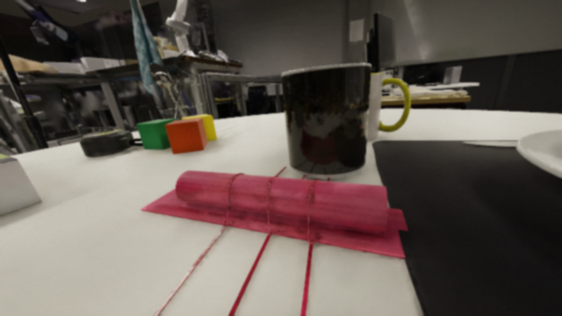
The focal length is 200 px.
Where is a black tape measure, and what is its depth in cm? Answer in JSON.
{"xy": [124, 140], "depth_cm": 37.2}
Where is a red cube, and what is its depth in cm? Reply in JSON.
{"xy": [185, 142], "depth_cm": 32.7}
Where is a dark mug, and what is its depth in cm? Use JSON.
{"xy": [339, 94], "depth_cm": 16.9}
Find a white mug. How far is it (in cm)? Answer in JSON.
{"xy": [372, 135], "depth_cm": 30.3}
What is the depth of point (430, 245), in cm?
10.7
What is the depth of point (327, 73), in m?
0.164
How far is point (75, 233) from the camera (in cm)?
14.9
